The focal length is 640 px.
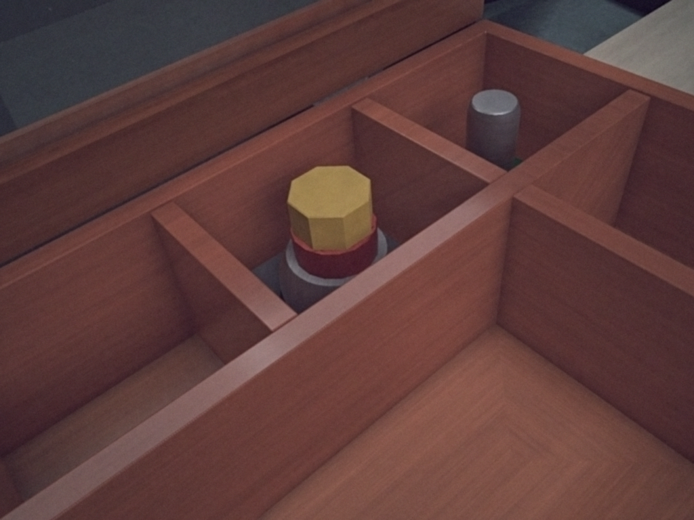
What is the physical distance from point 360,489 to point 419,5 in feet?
0.459

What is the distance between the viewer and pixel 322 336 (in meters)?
0.129

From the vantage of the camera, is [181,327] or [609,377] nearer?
[609,377]

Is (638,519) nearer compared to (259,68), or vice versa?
(638,519)

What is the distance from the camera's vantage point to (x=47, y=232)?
0.495ft

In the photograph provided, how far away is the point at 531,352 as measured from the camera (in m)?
0.178

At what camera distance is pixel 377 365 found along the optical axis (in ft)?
0.496

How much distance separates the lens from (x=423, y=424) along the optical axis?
16.4cm

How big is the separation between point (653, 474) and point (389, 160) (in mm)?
105

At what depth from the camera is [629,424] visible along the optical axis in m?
0.160

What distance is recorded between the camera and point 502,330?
184 millimetres

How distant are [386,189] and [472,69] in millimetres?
57

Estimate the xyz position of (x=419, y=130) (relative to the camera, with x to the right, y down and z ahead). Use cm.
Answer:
(2.0, -3.5, 17.5)

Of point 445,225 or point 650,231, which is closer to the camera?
point 445,225

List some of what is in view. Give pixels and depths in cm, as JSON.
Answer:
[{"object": "cap", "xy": [341, 219], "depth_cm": 15.1}]

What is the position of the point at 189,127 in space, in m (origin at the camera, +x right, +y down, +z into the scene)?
(-0.040, -0.034, 0.162)

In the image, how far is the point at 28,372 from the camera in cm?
15.9

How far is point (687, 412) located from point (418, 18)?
0.434 ft
